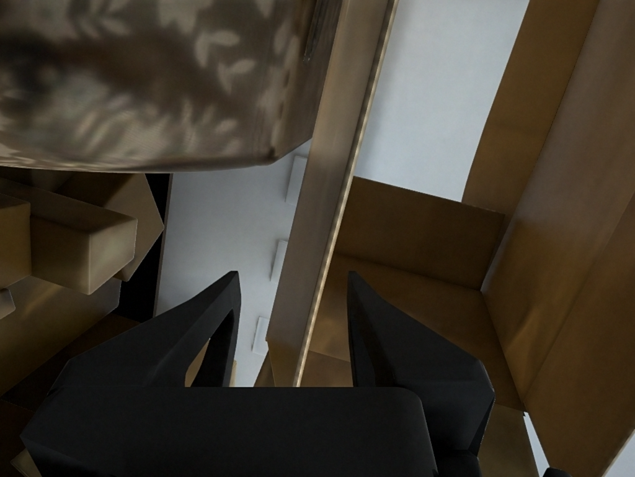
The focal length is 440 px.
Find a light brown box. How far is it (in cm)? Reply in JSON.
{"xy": [75, 243], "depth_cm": 45.4}
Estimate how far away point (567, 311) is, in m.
0.313
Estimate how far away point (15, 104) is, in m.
0.243
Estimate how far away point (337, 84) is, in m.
0.244
